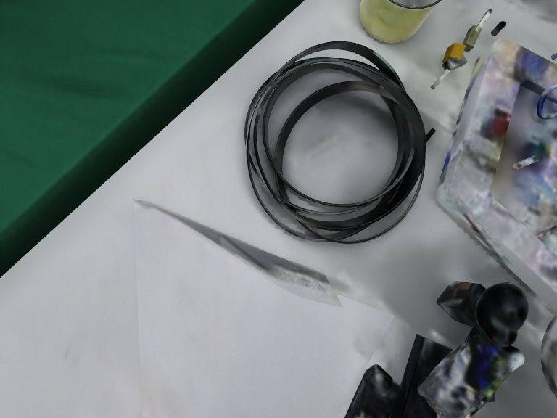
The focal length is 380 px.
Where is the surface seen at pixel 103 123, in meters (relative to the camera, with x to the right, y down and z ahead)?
(-0.215, -0.105, 0.472)

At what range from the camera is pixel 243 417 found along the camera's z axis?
463mm

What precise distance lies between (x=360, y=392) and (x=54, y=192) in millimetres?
442

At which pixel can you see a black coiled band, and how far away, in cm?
[384,64], 45.5 cm

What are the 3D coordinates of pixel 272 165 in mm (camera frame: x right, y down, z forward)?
(-8, -54, 481)

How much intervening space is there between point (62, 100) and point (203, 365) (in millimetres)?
367

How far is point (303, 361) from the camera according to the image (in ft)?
1.550

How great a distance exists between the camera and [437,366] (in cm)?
43.3

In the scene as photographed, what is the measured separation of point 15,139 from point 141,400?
348 millimetres

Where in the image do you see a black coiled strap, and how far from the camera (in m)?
[398,166], 0.482 m

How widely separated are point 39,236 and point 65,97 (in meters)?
0.196

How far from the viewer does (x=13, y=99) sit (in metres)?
0.471

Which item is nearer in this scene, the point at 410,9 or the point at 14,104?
the point at 410,9

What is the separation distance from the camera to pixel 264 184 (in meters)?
0.468

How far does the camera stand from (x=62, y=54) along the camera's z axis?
1.574 ft

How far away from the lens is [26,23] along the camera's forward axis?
483 millimetres

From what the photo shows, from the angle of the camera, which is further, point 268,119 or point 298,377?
point 268,119

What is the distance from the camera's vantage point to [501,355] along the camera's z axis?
41.2 centimetres
